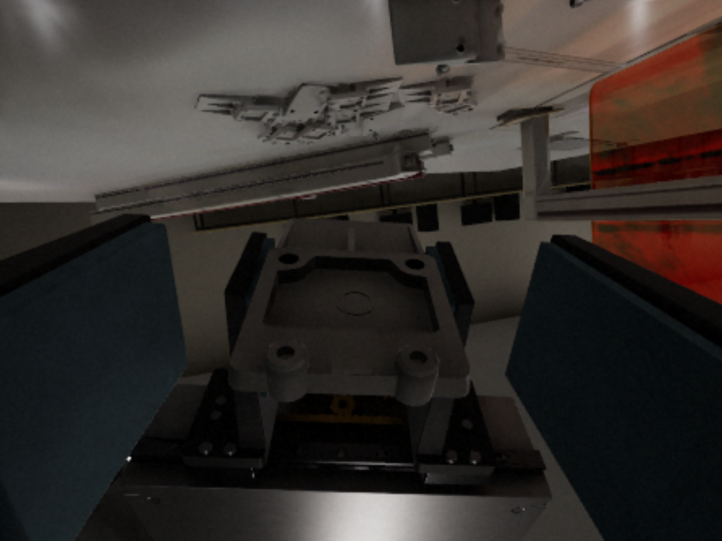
Q: Aligning with the bracket near (476, 25). Lateral correction? Vertical correction? Use a full sentence.
A: Centering the claw on the bracket near (476, 25) means moving it 0.091 m right and 0.091 m up.
Q: Compute the distance along the gripper's forward axis from the finger tips to the bracket near (476, 25). Use a full sentence.
A: Along the tool axis, the bracket near (476, 25) sits beyond the tool tip by 0.259 m.
